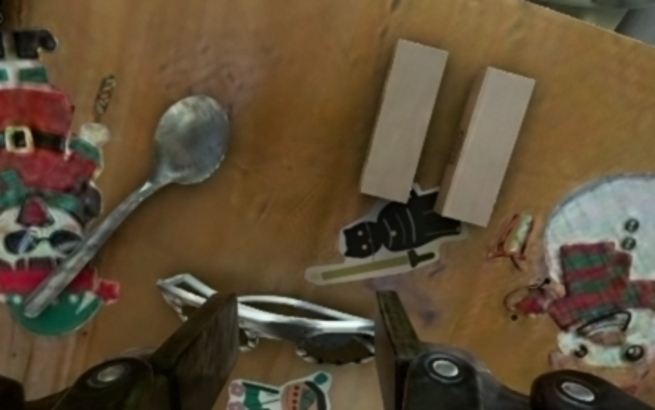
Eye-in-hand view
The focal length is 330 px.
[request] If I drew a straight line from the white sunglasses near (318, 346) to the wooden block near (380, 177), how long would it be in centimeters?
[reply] 9.2
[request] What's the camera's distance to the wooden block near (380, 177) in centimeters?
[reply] 16.2
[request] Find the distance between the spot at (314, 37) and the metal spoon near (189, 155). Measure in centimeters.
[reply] 9.0
